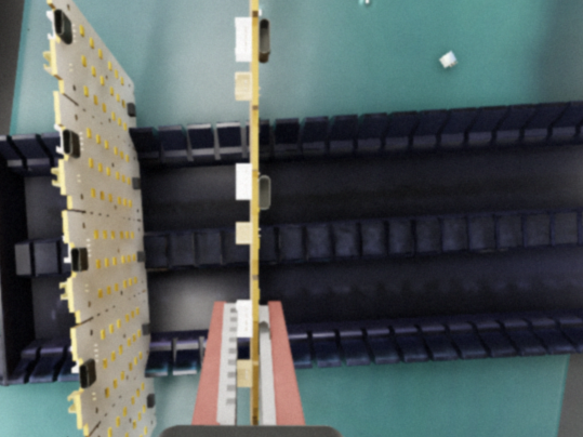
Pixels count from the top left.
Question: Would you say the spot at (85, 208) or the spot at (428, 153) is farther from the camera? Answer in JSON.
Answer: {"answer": "spot at (428, 153)"}

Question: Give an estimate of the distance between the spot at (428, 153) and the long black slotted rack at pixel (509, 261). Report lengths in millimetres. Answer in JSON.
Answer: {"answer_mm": 83}

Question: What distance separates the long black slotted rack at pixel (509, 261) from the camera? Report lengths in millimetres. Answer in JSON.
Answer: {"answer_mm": 285}

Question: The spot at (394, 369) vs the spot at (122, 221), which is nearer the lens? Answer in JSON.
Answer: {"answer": "spot at (122, 221)"}

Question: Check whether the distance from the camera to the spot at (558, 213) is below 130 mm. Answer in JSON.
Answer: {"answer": false}

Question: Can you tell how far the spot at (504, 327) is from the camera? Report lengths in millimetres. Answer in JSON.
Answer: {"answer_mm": 264}

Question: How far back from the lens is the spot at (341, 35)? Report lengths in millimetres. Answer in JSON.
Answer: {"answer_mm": 284}

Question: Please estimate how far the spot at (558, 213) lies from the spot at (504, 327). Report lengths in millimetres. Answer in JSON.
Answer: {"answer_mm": 72}

